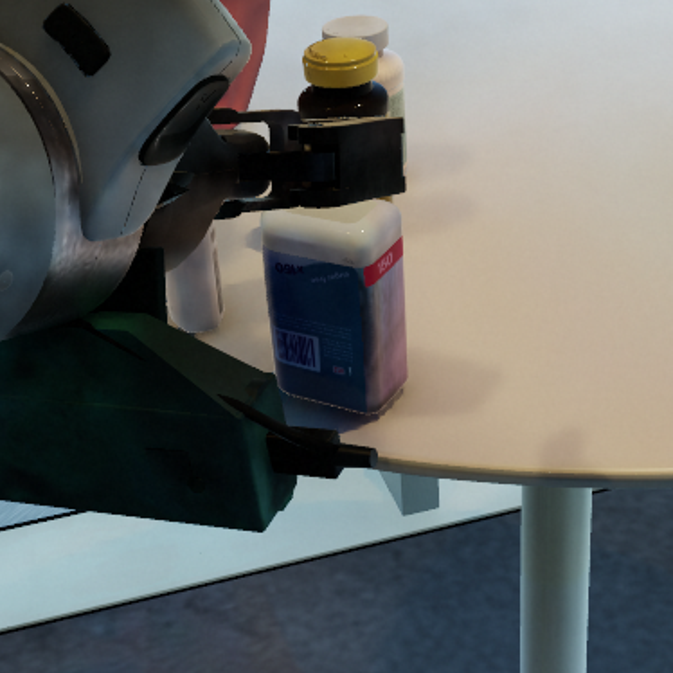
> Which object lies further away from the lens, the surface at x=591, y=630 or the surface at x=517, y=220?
surface at x=591, y=630
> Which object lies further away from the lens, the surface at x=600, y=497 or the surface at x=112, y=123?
surface at x=600, y=497
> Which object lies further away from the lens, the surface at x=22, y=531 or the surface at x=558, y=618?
surface at x=22, y=531
